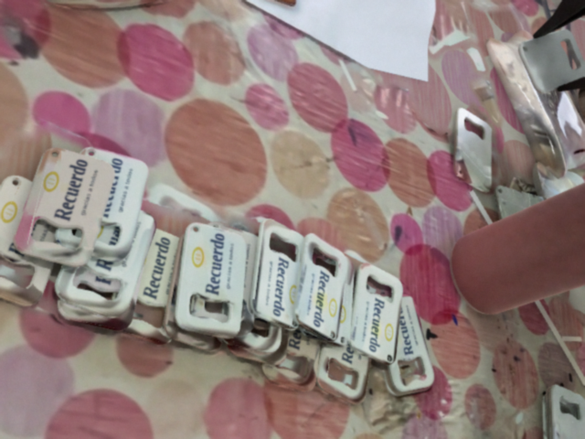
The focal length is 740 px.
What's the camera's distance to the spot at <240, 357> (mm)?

493 mm

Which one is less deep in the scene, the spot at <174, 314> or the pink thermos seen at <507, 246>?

the spot at <174, 314>

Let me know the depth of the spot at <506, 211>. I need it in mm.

720 mm

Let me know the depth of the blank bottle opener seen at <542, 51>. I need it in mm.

610 mm

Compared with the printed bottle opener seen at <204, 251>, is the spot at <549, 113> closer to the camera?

nope

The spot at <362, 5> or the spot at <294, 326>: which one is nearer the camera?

the spot at <294, 326>

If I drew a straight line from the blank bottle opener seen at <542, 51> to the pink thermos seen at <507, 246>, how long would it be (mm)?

164 mm

